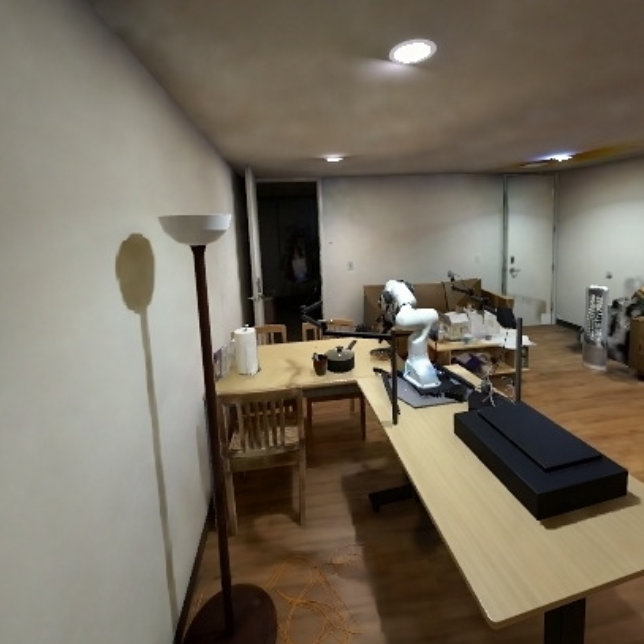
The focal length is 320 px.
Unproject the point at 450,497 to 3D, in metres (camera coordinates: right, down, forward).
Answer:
(0.438, 0.546, 1.210)

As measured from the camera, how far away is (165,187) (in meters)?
1.415

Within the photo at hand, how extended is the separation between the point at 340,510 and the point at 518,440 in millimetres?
1343

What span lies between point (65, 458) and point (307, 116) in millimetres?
1912

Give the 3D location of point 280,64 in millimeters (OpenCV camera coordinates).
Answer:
(-173, -1107, 1146)

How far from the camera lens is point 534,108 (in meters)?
1.718

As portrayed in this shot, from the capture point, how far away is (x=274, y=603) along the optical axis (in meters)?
1.829

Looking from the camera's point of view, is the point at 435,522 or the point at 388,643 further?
the point at 388,643

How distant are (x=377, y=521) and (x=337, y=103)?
2446 mm

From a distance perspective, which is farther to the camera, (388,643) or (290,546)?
(290,546)

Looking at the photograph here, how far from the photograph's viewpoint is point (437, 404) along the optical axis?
5.611 ft

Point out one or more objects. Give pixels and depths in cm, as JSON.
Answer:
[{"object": "chair", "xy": [244, 454], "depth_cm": 202.2}]

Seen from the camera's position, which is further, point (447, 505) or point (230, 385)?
point (230, 385)

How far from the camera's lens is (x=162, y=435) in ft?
4.781

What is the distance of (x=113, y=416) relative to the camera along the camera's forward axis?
1063 mm

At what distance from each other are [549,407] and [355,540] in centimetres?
221.1

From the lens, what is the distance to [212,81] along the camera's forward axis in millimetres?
1289

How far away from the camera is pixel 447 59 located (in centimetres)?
112.7
